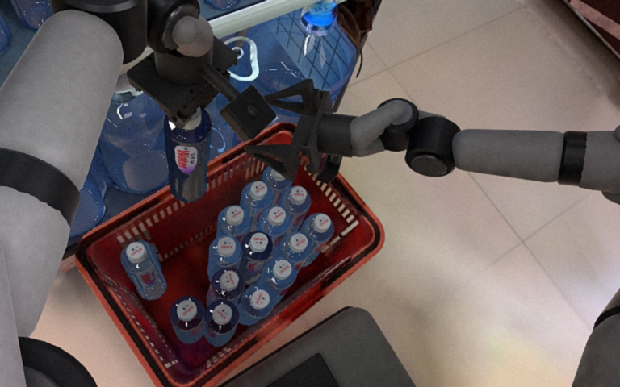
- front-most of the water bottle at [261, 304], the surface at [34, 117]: The surface at [34, 117].
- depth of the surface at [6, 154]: 9.4 in.
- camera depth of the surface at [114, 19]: 12.6 in.
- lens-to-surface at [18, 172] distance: 9.3 in.
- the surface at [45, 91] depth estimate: 10.5 in.
